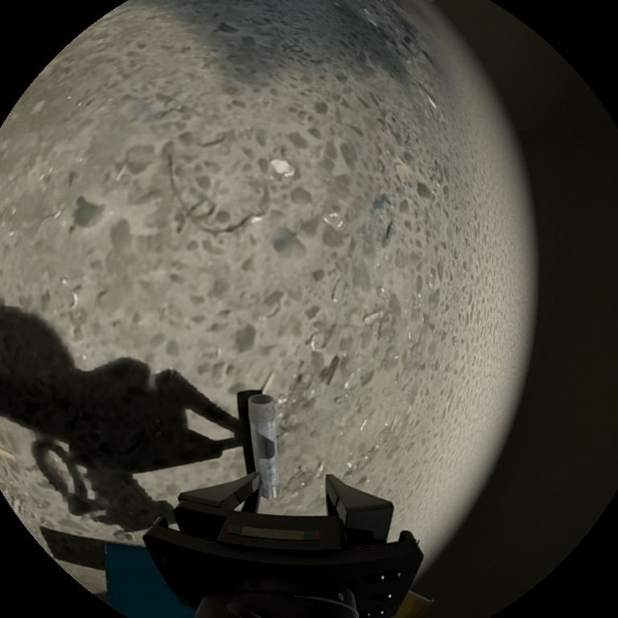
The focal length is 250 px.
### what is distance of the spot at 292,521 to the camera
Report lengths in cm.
The spot at 292,521 sits about 6.9 cm away.

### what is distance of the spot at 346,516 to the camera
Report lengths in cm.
The spot at 346,516 sits about 7.4 cm away.

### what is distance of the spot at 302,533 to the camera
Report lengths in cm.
The spot at 302,533 sits about 6.2 cm away.

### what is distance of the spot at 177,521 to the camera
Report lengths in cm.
The spot at 177,521 sits about 6.7 cm away.

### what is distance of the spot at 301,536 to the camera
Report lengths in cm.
The spot at 301,536 sits about 6.0 cm away.

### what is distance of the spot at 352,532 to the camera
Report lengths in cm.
The spot at 352,532 sits about 7.3 cm away.

